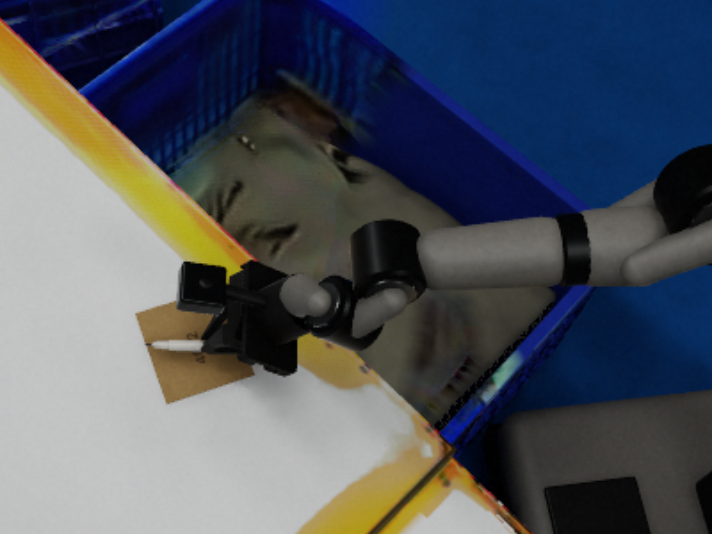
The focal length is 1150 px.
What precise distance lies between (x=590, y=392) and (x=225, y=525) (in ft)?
3.695

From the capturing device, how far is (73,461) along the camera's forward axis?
1.111 m

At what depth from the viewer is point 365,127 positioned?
6.737ft

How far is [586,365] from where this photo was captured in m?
2.105

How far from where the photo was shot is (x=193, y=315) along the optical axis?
46.95 inches

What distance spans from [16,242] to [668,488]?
109.7cm

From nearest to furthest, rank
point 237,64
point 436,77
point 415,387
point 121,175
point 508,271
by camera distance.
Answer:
1. point 508,271
2. point 121,175
3. point 415,387
4. point 237,64
5. point 436,77

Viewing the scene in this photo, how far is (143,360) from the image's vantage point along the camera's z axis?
1166 millimetres

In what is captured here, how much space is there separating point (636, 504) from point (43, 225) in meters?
1.030

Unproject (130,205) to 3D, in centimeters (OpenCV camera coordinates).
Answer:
(-24.6, -6.7, 124.6)

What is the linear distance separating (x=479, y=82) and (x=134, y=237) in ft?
4.248

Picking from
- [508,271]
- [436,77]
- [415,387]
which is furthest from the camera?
[436,77]

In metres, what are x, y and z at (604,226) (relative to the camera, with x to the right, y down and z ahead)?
(0.212, -0.034, 0.981)

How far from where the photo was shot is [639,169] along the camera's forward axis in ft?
7.602

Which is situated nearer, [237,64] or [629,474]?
[629,474]

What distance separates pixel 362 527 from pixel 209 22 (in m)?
1.062

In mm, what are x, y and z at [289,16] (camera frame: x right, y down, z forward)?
(-116, -434, 1988)

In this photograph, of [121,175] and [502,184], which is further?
[502,184]

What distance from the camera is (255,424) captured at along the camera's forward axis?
3.767 ft

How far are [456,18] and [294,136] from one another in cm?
51.3

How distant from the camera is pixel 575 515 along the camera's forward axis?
1.757 metres

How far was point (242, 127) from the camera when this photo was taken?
7.206 feet

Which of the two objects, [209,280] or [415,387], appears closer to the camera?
[209,280]
